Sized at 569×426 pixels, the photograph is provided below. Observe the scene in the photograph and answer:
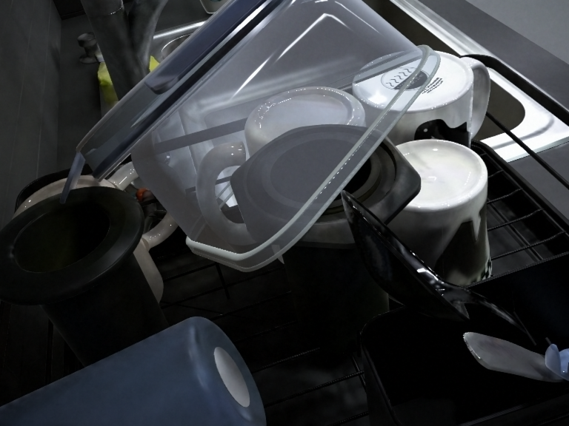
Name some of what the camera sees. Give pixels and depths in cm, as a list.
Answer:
- serving spoon (416, 275): 19.1 cm
- black dish rack (554, 222): 42.1 cm
- container lid (135, 121): 26.7 cm

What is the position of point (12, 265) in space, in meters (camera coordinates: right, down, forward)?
(-0.134, 0.026, 0.276)

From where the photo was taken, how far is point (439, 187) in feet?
1.138

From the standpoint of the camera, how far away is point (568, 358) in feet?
0.746

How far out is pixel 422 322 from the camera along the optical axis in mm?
262

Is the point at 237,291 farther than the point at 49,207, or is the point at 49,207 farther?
the point at 237,291

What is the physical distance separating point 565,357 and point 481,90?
0.293m

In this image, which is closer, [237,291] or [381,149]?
[381,149]

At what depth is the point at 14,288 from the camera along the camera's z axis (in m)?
0.264

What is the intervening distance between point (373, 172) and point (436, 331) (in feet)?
0.285

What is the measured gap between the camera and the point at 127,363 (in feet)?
0.849

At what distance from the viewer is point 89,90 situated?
81.7cm

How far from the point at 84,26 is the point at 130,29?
0.443 metres

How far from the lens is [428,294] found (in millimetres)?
196

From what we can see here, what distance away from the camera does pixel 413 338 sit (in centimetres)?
27.1

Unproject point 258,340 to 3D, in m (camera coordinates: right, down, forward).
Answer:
(-0.020, 0.097, 0.425)

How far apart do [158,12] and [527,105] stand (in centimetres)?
42.1

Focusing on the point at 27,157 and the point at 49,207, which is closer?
the point at 49,207
